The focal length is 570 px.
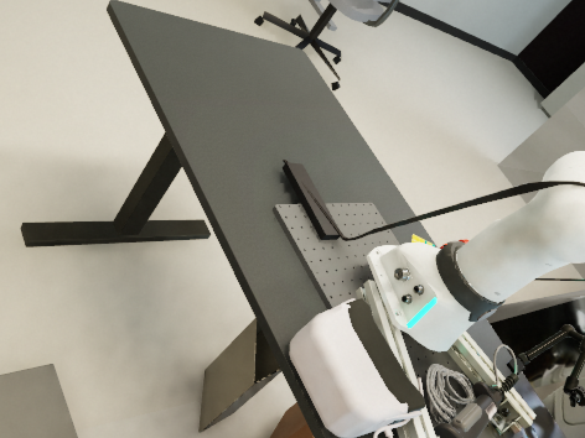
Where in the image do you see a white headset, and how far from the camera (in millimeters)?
(343, 364), 800 millimeters

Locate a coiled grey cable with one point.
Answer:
(434, 402)

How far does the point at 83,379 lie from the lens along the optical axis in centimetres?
143.6

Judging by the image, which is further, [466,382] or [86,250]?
[86,250]

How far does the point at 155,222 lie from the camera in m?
1.88

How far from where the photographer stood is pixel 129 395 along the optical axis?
4.842 feet

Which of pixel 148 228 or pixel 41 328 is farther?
pixel 148 228

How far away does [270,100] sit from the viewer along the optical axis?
1.35 meters

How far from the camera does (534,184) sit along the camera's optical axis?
2.561ft

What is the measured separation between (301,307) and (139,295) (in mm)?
880

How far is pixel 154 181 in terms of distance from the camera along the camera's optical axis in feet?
5.28

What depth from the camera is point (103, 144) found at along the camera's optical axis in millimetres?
2021

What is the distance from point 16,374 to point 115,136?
1.02 m

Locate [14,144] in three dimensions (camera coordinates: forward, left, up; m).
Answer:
(1.797, 0.869, 0.234)

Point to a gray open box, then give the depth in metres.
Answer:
[229, 373], 1.486 metres

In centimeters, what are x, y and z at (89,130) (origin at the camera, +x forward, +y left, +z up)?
(202.6, 71.5, 31.2)

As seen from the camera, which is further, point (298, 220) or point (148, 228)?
point (148, 228)

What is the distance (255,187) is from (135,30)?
1.452 feet

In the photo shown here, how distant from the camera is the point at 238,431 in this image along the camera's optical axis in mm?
1586

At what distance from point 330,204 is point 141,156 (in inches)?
44.22
